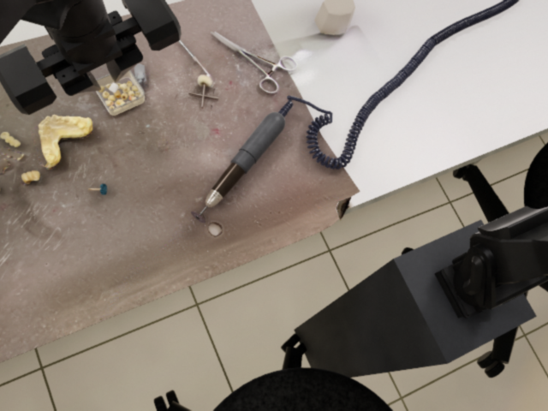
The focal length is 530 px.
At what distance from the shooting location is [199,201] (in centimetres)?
65.9

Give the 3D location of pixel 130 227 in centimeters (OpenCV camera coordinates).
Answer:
(-17.0, 2.6, 63.7)

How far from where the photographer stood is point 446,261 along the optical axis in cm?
67.9

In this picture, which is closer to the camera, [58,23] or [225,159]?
[58,23]

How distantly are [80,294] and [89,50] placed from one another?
0.266m

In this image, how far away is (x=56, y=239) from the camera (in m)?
0.620

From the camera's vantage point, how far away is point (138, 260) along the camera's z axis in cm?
62.5

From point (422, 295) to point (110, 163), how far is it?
1.376ft

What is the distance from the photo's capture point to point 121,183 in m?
0.653

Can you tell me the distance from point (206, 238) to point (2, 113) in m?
0.295

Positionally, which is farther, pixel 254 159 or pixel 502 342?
pixel 502 342

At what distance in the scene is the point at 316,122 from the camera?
0.706 m

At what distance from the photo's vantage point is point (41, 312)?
0.591 metres

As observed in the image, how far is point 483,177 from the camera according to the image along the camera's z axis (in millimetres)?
1486

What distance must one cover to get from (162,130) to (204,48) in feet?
0.454

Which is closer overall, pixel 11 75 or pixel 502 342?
pixel 11 75

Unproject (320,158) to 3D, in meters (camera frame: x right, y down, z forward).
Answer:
(0.060, -0.060, 0.683)

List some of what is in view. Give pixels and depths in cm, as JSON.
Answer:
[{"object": "yellow dental model", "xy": [80, 128], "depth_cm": 64.5}, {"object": "gray rotary handpiece", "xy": [259, 138], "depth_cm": 66.8}, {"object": "dark coiled handpiece cord", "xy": [423, 50], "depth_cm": 77.0}, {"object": "steel hemostat forceps", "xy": [235, 48], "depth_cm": 73.6}, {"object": "clear plastic box", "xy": [125, 106], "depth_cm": 67.2}]
